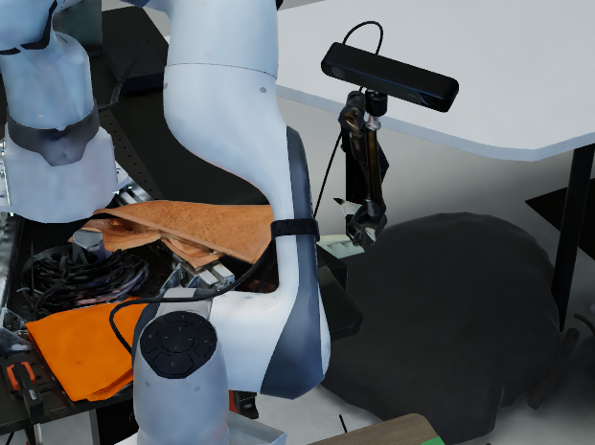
pixel (298, 248) further from lens than pixel (331, 408)
Return a boolean.
Answer:
False
pixel (248, 146) further from lens than the clamp at pixel (32, 395)
Return a boolean.
Answer:
False
pixel (251, 371) further from lens than pixel (367, 224)
Return a boolean.
Answer:
False
the black cable coil at pixel (45, 260) further from lens than pixel (121, 76)
Return a boolean.
Answer:
False
Is it more than 100 cm from the camera to pixel (268, 227)? Return a boolean.
Answer:
True
Between the black cable coil at pixel (45, 260) and the clamp at pixel (32, 395), how far is it? In centimeters, please.
Answer:
roughly 23 cm
distance from pixel (298, 248) to pixel (268, 227)? In centimeters, please.
Answer:
50 cm or so.
